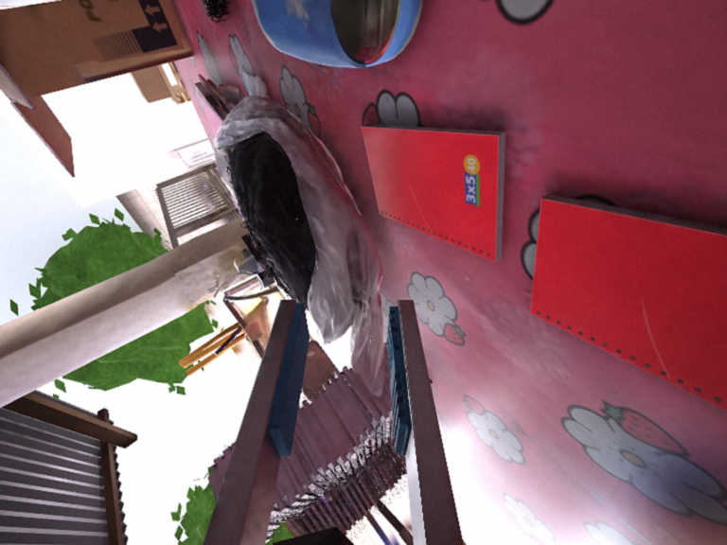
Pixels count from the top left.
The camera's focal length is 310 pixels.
What's the straight distance from the red notebook at (434, 165) over to the plastic bag at (341, 308) (centimetres)?
roughly 19.6 cm
How much larger is the depth of the plastic bag at (341, 308) than that of the red notebook at (434, 165) (centimetres)?
roughly 14.4 cm
what depth is point (273, 270) at
Use centimetres.
roughly 42.6 cm
How far is point (59, 158) from where the picture was taken (centimetres)?
roughly 56.7 cm
How far does the camera sit from point (677, 542) (centimetres)?
roughly 20.4 cm
